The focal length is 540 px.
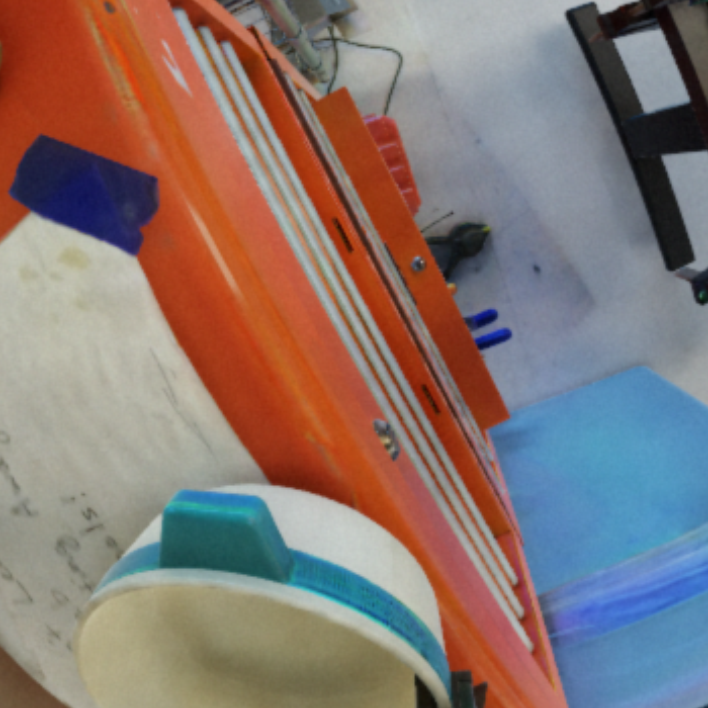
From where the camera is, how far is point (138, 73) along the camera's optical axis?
0.516ft

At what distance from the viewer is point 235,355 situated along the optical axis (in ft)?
0.58

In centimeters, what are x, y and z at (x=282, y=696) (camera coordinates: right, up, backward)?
(-3.6, -15.2, -20.8)

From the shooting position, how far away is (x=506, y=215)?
1.08 meters

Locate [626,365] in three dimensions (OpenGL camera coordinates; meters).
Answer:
(0.630, -0.033, -1.153)

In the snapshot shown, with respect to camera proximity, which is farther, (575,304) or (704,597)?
(575,304)

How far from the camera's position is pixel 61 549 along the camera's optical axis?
212 mm

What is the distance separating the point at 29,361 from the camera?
183 mm

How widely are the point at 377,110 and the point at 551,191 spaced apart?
1.336ft

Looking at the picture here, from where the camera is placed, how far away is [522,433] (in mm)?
1072

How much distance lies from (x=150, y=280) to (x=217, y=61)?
226mm

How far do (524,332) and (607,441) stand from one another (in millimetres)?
344

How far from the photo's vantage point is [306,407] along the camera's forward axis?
18.3 centimetres

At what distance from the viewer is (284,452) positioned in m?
0.18

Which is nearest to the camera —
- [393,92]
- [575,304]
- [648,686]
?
[648,686]

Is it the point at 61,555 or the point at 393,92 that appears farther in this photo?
the point at 393,92

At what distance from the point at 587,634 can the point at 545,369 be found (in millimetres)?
750
